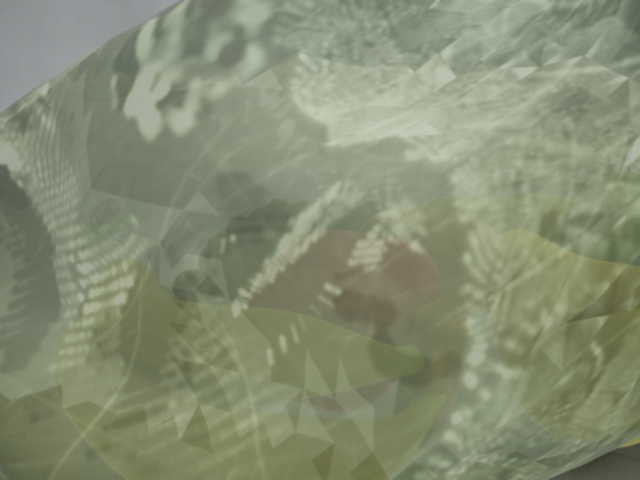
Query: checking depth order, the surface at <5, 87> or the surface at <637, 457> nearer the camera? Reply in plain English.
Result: The surface at <637, 457> is closest.
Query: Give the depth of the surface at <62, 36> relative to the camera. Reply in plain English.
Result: Looks like 56.8 cm.
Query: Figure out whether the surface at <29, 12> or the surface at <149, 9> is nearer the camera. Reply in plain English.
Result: Should be the surface at <29, 12>.
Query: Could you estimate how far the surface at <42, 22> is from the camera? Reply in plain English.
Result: Depth: 54.4 cm.
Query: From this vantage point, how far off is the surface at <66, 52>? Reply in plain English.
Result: Maybe 57.5 cm.
